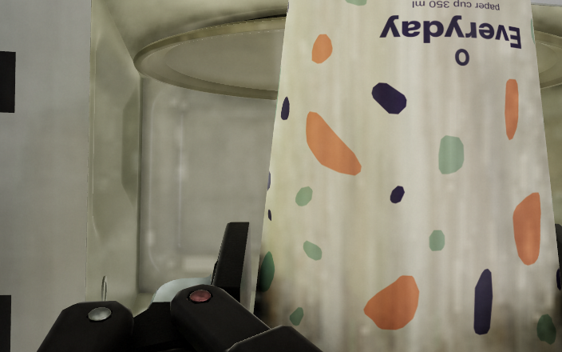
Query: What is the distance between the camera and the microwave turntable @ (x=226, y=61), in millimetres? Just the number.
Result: 385
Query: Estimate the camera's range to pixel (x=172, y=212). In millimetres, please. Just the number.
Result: 536
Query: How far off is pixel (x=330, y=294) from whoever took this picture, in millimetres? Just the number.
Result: 117
